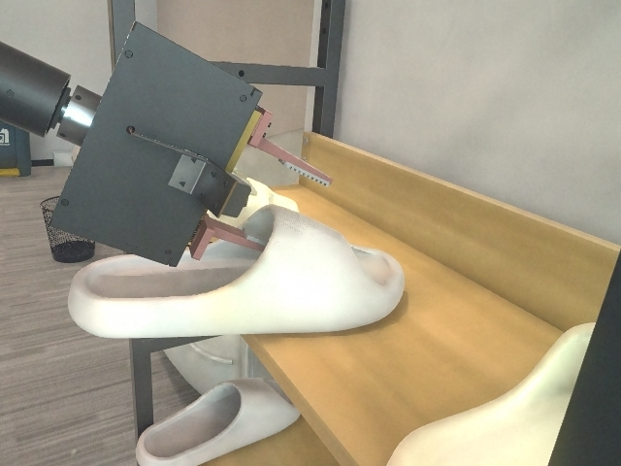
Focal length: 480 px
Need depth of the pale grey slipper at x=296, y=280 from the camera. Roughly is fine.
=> 35 centimetres.
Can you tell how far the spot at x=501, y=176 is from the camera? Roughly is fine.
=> 49 centimetres.
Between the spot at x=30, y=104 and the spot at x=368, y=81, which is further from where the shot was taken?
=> The spot at x=368, y=81.
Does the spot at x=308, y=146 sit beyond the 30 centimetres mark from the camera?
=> Yes.
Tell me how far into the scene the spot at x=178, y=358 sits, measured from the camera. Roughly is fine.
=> 131 centimetres.
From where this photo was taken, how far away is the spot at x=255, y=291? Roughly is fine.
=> 34 centimetres.
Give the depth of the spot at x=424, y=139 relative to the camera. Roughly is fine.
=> 57 centimetres.
